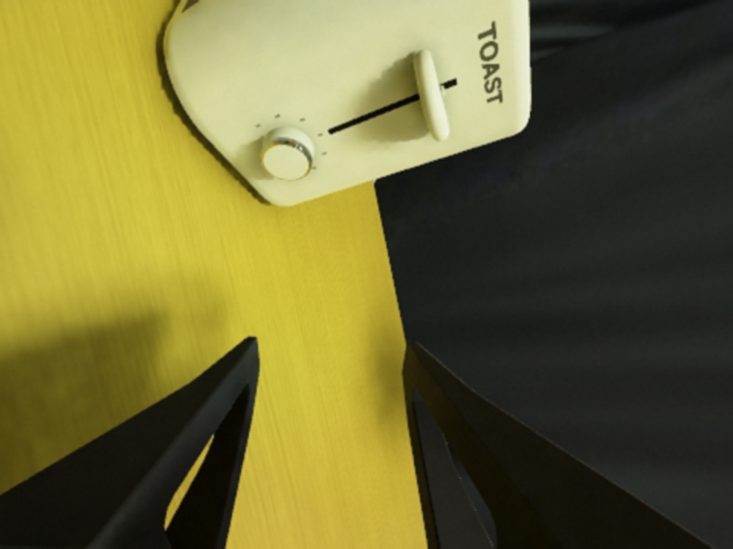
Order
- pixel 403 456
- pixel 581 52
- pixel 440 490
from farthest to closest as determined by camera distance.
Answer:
pixel 581 52, pixel 403 456, pixel 440 490

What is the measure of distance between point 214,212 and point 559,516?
7.52 inches

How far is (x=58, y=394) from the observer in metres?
0.10

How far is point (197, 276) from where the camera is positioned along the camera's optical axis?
0.559 feet

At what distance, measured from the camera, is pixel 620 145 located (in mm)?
783

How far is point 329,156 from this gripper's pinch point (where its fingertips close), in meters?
0.12

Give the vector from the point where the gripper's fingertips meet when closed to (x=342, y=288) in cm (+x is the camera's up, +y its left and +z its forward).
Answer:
(1.2, 1.3, 22.7)

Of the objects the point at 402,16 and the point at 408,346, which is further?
the point at 402,16

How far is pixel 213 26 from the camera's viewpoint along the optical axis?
0.15 m

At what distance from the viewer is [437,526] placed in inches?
3.42

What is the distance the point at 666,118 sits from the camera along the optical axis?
2.442ft

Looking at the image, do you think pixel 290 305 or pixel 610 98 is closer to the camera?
pixel 290 305

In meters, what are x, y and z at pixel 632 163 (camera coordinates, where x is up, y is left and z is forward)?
(0.224, -0.529, 0.788)

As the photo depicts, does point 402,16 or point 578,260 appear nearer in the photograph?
point 402,16

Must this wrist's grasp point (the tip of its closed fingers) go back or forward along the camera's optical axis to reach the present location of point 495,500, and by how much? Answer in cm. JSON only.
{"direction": "back", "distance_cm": 5.6}

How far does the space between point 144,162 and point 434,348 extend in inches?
35.93

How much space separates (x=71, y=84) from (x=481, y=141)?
18.8 cm

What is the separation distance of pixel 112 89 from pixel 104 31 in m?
0.03

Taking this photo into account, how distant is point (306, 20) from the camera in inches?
5.51

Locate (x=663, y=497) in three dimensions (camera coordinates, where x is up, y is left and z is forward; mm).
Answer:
(-485, -632, 851)

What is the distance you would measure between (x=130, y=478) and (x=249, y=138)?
6.71 inches

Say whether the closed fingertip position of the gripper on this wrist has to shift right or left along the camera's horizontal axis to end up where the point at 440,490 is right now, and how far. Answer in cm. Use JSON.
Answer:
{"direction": "right", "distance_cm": 3.0}

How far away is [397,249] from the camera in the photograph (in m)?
0.95

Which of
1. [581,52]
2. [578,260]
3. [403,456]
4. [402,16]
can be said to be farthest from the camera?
[578,260]

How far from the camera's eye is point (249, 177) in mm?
205

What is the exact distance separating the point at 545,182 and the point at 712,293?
37.2cm

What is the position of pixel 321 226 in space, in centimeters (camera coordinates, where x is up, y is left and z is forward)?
(4.4, 4.4, 32.0)
